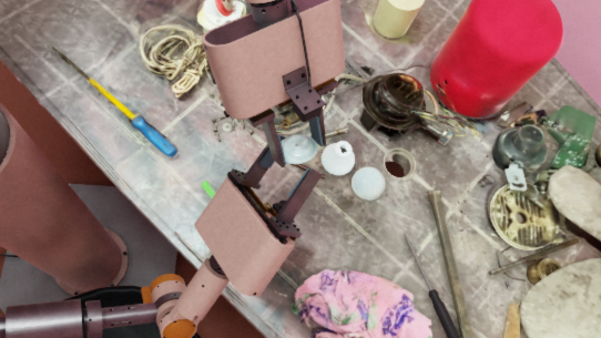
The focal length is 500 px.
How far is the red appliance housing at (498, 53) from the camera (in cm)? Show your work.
Actual size ≈ 15.1 cm
Endpoints: (461, 16), (527, 81)
Size in pixels = √((527 − 461)² + (81 − 16)²) = 93 px
Distance from the camera = focal length × actual size / size in pixels = 500 × 15.1 / 93 = 81.2 cm
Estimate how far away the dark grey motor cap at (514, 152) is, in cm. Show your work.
Actual size ≈ 9.2 cm
Endpoints: (492, 156), (546, 147)
Size in pixels = √((546 − 492)² + (156 − 147)²) = 55 px
Distance from the camera = focal length × actual size / size in pixels = 500 × 9.2 / 55 = 83.6 cm
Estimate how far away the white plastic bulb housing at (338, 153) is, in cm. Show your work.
Actual size ≈ 5.8 cm
Endpoints: (338, 142), (338, 175)
Size in pixels = 175 − 142 = 33 px
Distance from the camera = focal length × actual size / size in pixels = 500 × 5.8 / 33 = 87.9 cm
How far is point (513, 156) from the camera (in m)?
0.878
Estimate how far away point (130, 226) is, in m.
1.515
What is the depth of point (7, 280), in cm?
142.6
